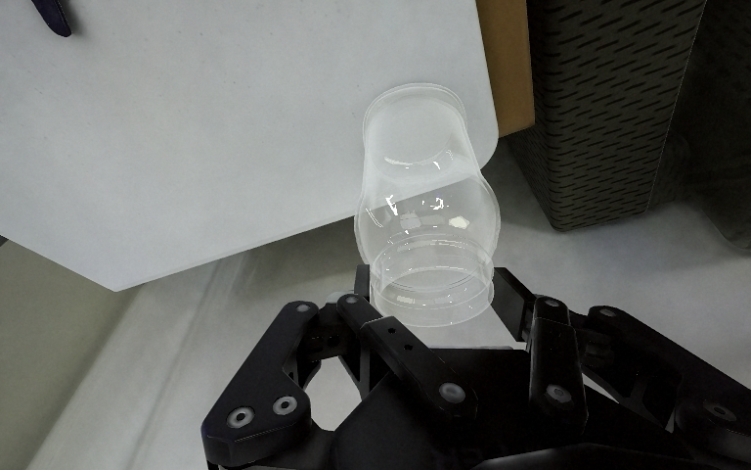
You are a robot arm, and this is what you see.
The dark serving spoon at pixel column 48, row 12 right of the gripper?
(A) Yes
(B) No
(B)
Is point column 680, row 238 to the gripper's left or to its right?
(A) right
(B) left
(A)
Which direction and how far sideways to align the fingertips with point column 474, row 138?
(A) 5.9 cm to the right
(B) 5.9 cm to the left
(A)
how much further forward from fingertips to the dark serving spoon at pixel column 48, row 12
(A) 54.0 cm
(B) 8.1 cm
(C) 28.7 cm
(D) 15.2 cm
(B)
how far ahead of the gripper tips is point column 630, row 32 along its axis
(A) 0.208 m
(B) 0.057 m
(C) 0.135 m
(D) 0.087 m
(C)
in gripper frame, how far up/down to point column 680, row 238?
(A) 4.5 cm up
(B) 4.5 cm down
(B)
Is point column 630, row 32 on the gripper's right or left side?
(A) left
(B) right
(B)
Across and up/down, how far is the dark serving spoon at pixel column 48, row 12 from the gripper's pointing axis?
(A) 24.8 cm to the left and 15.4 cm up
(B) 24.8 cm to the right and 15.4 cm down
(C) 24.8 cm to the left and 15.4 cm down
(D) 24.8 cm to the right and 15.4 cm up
(A)
